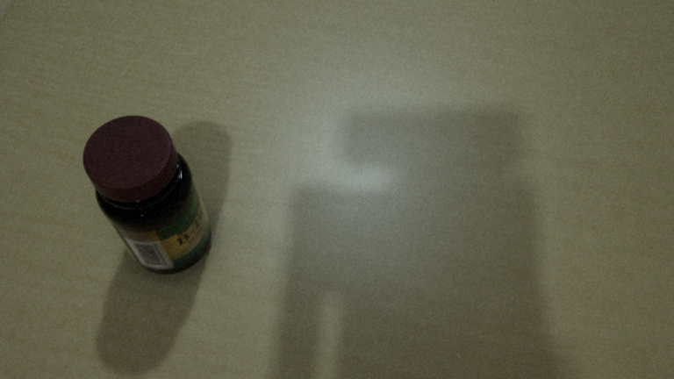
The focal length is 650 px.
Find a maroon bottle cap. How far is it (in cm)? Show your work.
Position in the image: (120, 146)
Edge pixels: (89, 179), (170, 138)
Size in the image = √((170 - 89)² + (179 - 138)²) = 91 px
True size ≈ 3.9 cm
Distance from the camera = focal length × true size / size in the image = 650 × 3.9 / 91 = 27.9 cm
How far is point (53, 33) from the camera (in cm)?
44.9
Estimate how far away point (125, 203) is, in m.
0.297
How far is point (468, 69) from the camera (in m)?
0.438
